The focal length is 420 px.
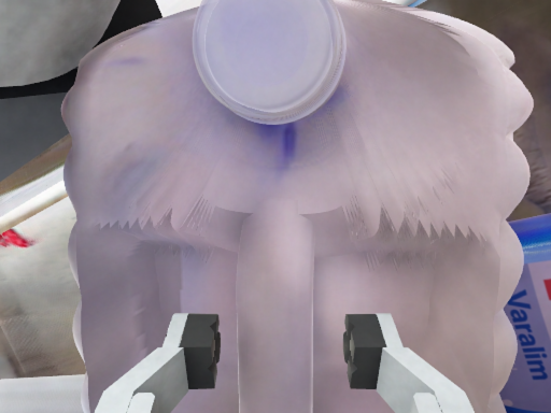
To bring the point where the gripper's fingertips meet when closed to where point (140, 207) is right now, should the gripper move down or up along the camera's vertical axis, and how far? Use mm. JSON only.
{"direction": "up", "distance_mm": 41}

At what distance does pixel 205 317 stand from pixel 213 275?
5.8 centimetres

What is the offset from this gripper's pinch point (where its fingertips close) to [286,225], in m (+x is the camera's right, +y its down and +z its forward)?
(0.002, -0.034, 0.006)

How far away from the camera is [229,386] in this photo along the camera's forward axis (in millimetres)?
183

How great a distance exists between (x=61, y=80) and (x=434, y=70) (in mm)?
147

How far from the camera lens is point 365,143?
0.149 metres

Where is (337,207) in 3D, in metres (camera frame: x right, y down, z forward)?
(0.022, 0.000, 0.150)

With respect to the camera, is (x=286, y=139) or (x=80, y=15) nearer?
(x=80, y=15)

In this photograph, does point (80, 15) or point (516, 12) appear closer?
point (80, 15)

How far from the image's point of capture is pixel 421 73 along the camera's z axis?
0.469ft

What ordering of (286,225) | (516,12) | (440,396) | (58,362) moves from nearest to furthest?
(440,396) < (286,225) < (516,12) < (58,362)

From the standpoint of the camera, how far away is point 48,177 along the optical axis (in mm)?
609

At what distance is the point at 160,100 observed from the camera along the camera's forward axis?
0.530 feet

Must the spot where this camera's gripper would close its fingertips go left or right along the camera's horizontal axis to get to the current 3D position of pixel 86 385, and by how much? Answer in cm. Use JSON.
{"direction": "left", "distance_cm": 7.7}

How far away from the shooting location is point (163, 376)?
4.66 inches

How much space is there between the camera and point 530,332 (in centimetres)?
35.7

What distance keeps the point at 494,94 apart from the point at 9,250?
0.819 m

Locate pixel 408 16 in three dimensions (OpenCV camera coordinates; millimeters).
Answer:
(43, -62, 137)

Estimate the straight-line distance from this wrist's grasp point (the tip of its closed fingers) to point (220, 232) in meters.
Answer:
0.044

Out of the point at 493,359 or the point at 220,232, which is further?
the point at 220,232

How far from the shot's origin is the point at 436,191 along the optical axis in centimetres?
13.4

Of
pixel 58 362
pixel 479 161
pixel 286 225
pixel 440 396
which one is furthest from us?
pixel 58 362

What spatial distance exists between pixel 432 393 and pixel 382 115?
90mm

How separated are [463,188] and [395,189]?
0.068 feet

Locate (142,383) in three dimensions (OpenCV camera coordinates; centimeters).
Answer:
(-3.5, 4.7, 11.1)

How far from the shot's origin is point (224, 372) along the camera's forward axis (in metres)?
0.191

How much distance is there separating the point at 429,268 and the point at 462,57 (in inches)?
3.41
